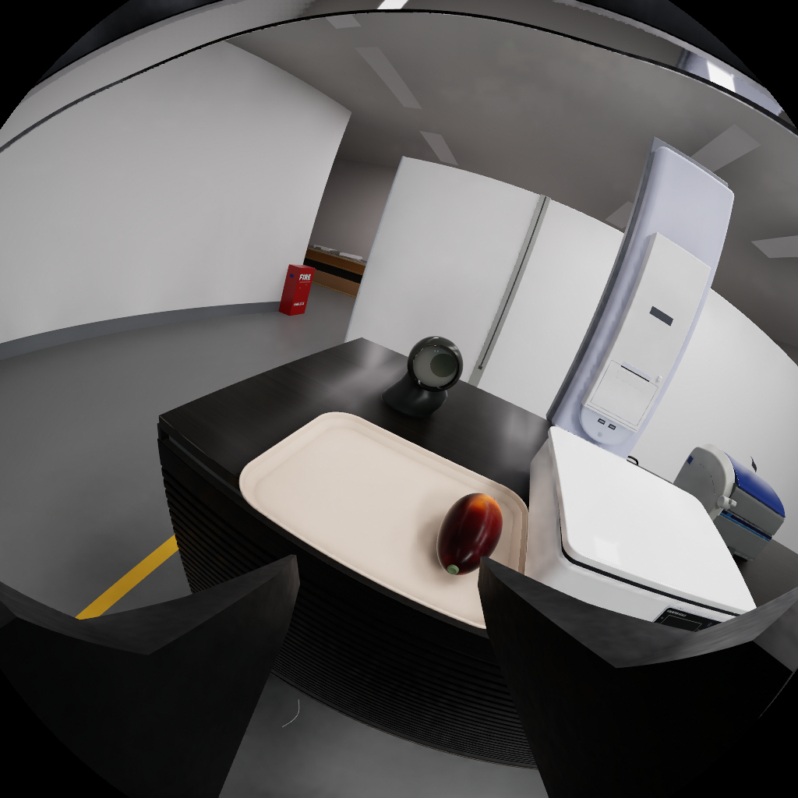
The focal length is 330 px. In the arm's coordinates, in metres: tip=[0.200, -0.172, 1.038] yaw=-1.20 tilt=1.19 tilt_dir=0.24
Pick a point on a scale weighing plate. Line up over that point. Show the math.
Scale weighing plate: at (613, 528)
Going straight down, the gripper lands at: (282, 742)
Error right in the picture ≈ 0.284 m
Error up in the picture ≈ 0.149 m
Picture right, in the arm's axes = (cos(yaw), sin(yaw)) = (cos(-1.20), sin(-1.20)) = (0.362, -0.932)
Picture up, in the arm's axes = (-sin(yaw), cos(yaw)) = (0.932, 0.362)
Move = error right * picture right + error up * picture up = 0.284 * (0.362, -0.932) + 0.149 * (0.932, 0.362) = (0.242, -0.211) m
Goal = tip + move = (0.200, -0.172) + (0.242, -0.211) = (0.442, -0.383) m
Length of the move = sqrt(0.242^2 + (-0.211)^2) = 0.321 m
Lined up before moving (within 0.02 m)? 0.321 >= 0.02, so no
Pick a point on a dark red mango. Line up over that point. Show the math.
Dark red mango: at (477, 534)
Going straight down, the gripper lands at: (282, 742)
Error right in the picture ≈ 0.129 m
Error up in the picture ≈ 0.161 m
Picture right, in the arm's axes = (cos(yaw), sin(yaw)) = (cos(-1.20), sin(-1.20)) = (0.362, -0.932)
Picture up, in the arm's axes = (-sin(yaw), cos(yaw)) = (0.932, 0.362)
Move = error right * picture right + error up * picture up = 0.129 * (0.362, -0.932) + 0.161 * (0.932, 0.362) = (0.197, -0.062) m
Goal = tip + move = (0.200, -0.172) + (0.197, -0.062) = (0.397, -0.234) m
Length of the move = sqrt(0.197^2 + (-0.062)^2) = 0.207 m
Lined up before moving (within 0.02 m)? 0.207 >= 0.02, so no
